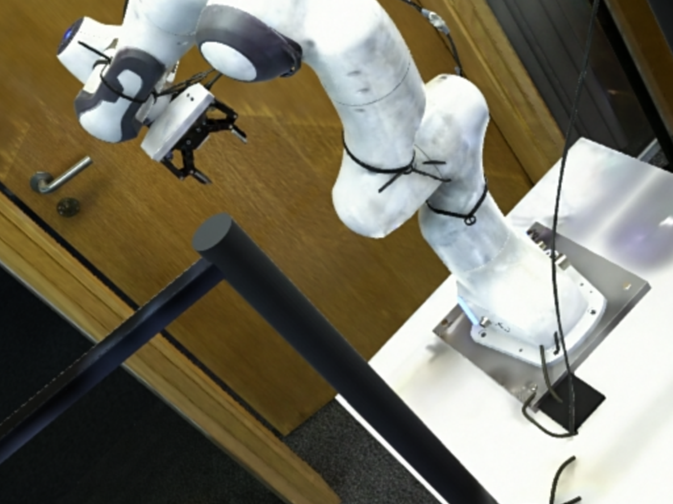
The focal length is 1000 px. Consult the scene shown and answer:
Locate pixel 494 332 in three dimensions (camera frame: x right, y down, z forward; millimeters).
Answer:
(239, 122, 1511)

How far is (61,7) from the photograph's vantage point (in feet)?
6.278

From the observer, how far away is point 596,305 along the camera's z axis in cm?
143.9

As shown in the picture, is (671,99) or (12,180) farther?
(671,99)

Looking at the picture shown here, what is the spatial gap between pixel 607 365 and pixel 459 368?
240mm

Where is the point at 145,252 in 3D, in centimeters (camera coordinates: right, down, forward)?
(-43.0, 0.1, 225.0)

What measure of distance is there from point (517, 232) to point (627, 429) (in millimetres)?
320

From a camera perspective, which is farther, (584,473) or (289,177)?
(289,177)

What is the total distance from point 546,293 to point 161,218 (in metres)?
1.065

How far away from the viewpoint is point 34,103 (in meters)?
1.990

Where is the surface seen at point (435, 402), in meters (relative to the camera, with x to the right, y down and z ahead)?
(0.151, 0.229, 1.527)

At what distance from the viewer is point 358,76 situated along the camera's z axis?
112.1cm

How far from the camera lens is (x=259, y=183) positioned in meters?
2.261

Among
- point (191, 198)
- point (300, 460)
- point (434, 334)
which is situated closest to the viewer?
point (434, 334)

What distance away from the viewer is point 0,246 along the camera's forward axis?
178.0 centimetres

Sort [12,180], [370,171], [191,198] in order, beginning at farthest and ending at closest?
[191,198] > [12,180] > [370,171]

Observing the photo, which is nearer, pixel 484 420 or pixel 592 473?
pixel 592 473

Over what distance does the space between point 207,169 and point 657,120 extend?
100.5cm

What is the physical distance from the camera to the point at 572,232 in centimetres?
158.6

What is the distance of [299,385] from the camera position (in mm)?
2607

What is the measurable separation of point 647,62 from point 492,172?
45.5 centimetres

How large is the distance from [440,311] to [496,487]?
35.0 centimetres

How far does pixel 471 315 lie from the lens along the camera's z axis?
1.523m
